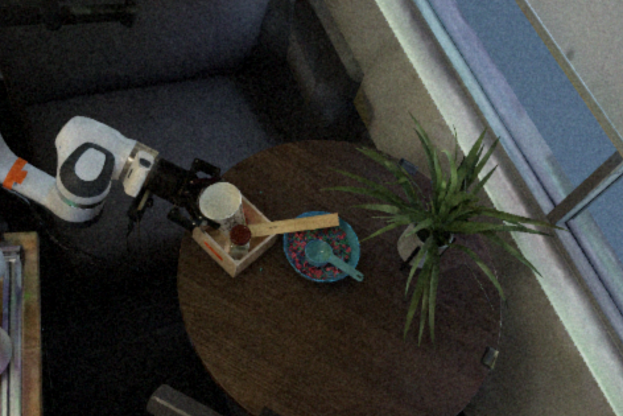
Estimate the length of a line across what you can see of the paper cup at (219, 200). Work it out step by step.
Actual span ≈ 9.6 cm
Edges: (211, 185), (233, 225)
Span in pixels = √((233 − 211)² + (225 − 185)²) = 46 px
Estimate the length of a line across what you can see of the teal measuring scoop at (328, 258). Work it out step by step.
Actual span ≈ 14.4 cm
Edges: (305, 247), (364, 276)
Span in pixels = √((364 − 305)² + (276 − 247)²) = 66 px
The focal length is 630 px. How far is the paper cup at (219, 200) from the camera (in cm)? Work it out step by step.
Distance = focal length × actual span ÷ span in pixels = 630 × 9.6 ÷ 46 = 131.5 cm
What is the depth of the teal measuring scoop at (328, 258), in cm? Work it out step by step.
Distance = focal length × actual span ÷ span in pixels = 630 × 14.4 ÷ 66 = 137.5 cm
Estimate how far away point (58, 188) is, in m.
1.159
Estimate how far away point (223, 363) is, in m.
1.281
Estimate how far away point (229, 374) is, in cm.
127.4
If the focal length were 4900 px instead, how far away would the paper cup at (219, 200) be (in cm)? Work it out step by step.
Distance = focal length × actual span ÷ span in pixels = 4900 × 9.6 ÷ 46 = 1022.6 cm
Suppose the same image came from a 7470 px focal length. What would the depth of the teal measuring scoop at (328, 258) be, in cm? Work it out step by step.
Distance = focal length × actual span ÷ span in pixels = 7470 × 14.4 ÷ 66 = 1629.8 cm
